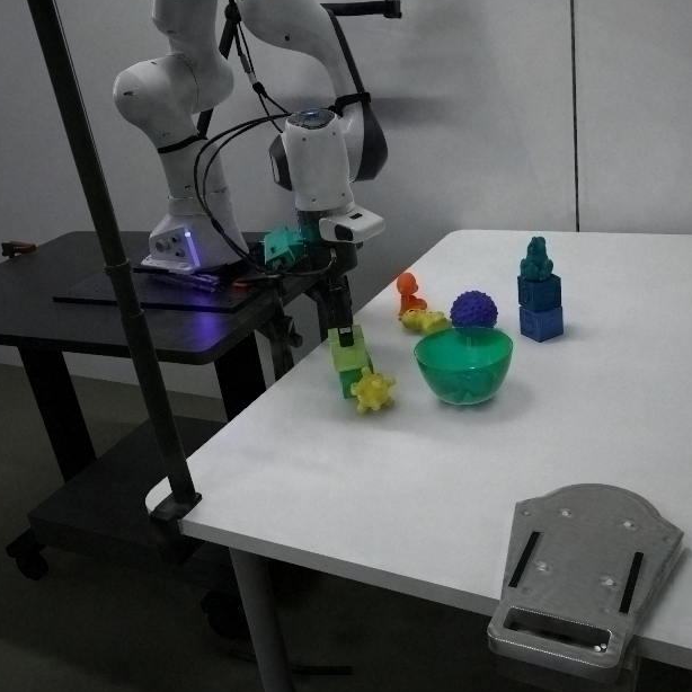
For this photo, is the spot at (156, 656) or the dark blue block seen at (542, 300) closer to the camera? dark blue block seen at (542, 300)
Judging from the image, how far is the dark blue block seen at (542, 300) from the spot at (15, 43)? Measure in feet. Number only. 6.5
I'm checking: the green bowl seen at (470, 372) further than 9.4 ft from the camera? no
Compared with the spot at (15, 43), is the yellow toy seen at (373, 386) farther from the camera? no
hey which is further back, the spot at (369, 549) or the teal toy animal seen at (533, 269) teal toy animal seen at (533, 269)
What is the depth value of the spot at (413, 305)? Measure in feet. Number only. 5.1
